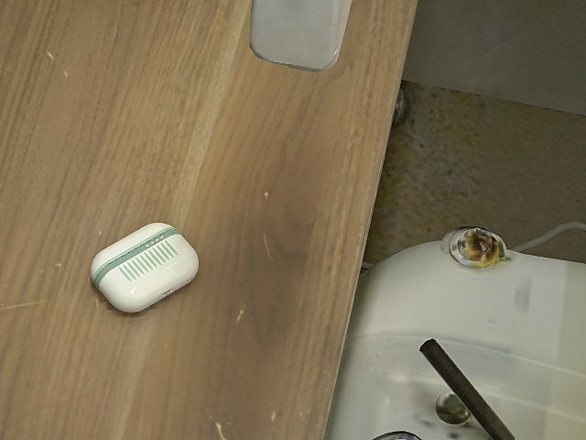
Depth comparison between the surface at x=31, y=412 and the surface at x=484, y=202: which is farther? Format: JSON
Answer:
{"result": "surface at x=484, y=202"}
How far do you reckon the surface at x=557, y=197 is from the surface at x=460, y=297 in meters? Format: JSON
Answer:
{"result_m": 0.58}
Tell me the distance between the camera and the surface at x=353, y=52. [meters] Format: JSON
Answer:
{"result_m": 1.24}
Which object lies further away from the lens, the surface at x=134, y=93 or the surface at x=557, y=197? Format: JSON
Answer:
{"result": "surface at x=557, y=197"}
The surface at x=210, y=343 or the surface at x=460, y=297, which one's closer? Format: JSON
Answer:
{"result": "surface at x=210, y=343"}
